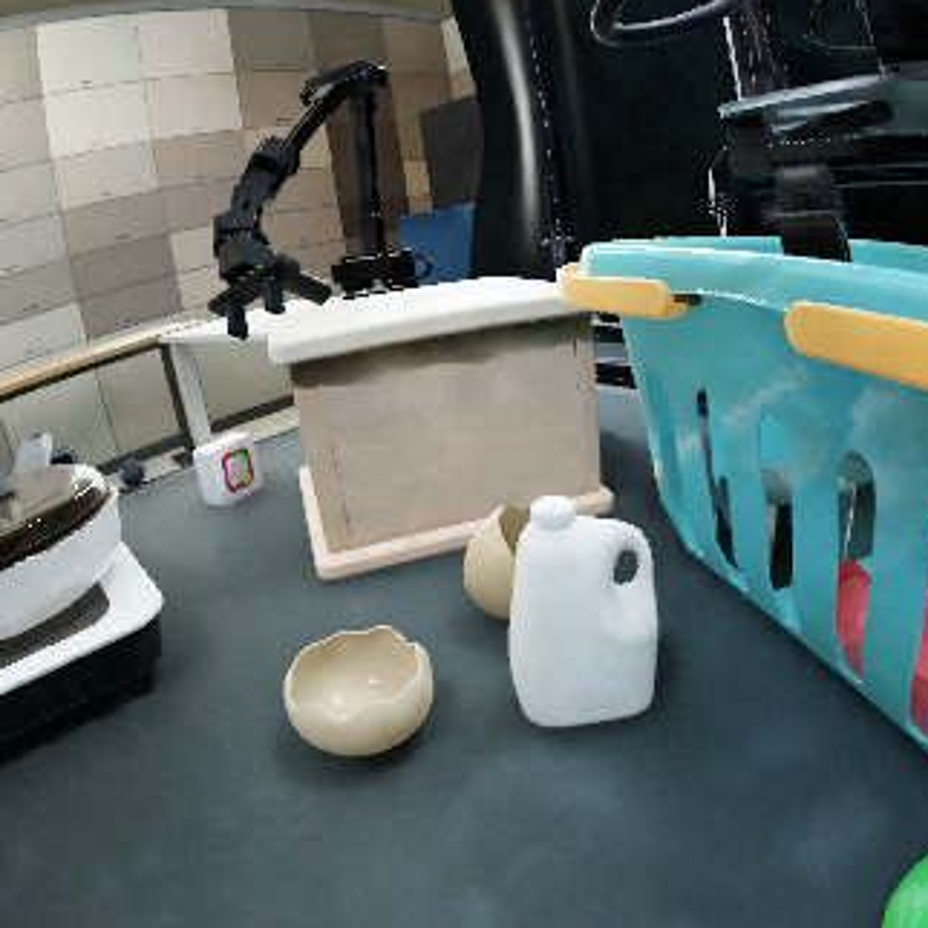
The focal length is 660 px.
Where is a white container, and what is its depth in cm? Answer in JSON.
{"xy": [566, 618], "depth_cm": 17.2}
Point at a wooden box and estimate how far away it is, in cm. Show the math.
Pixel: (494, 376)
Edges: (305, 447), (596, 383)
Span in pixels = sqrt((596 - 305)^2 + (447 - 383)^2) = 298 px
Physical span: about 13.5 cm
Distance = focal length * physical span / span in pixels = 660 * 13.5 / 298 = 29.9 cm
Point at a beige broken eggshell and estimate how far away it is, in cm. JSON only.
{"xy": [329, 693], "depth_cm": 21.2}
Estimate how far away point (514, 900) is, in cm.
13.9
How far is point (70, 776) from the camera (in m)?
0.192
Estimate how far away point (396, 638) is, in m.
0.210
